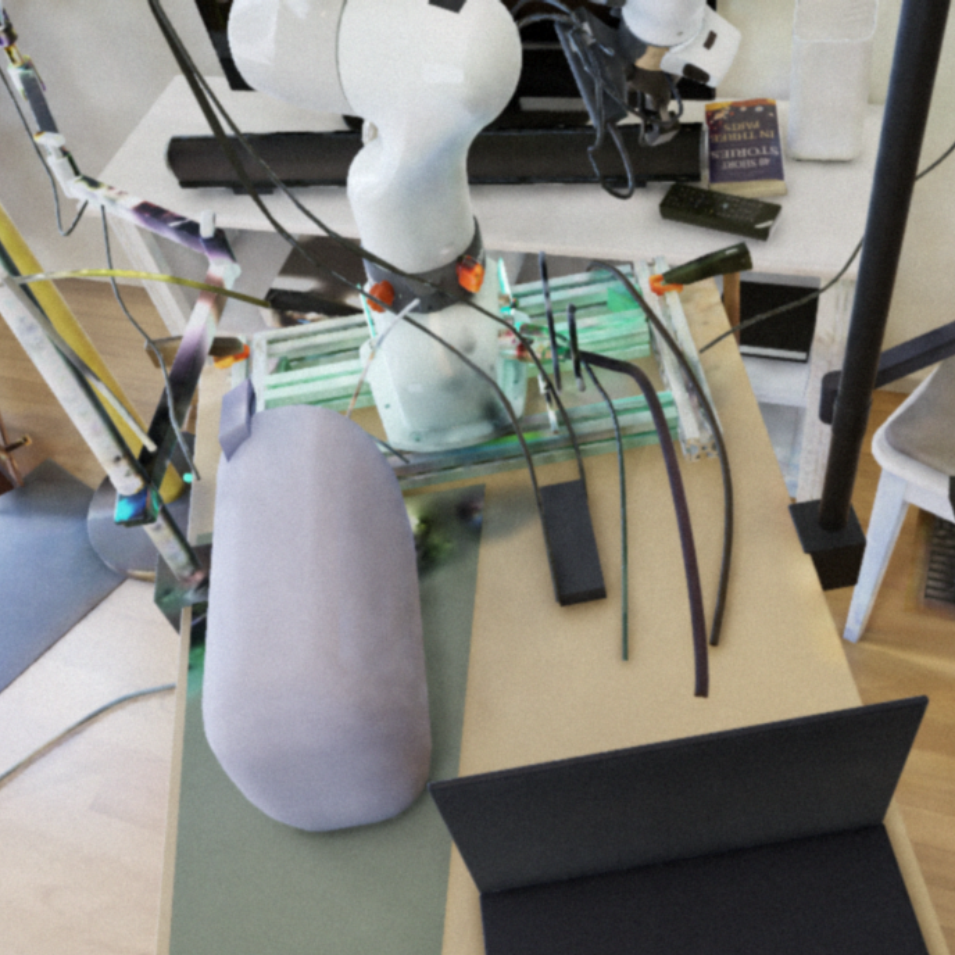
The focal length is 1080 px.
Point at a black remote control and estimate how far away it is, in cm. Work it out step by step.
Location: (733, 218)
Opposite edges: (662, 198), (777, 224)
Size in pixels = √((777 - 662)² + (224 - 198)²) = 118 px
Actual size ≈ 16.4 cm
Depth = focal length × actual size / size in pixels = 1080 × 16.4 / 118 = 150.1 cm
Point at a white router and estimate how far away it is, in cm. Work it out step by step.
Location: (819, 39)
Opposite edges: (791, 77), (869, 82)
Size in pixels = √((869 - 791)² + (82 - 77)²) = 78 px
Actual size ≈ 10.2 cm
Depth = focal length × actual size / size in pixels = 1080 × 10.2 / 78 = 141.2 cm
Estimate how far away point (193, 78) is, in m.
0.834
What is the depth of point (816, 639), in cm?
95.2
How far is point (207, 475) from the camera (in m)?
1.158
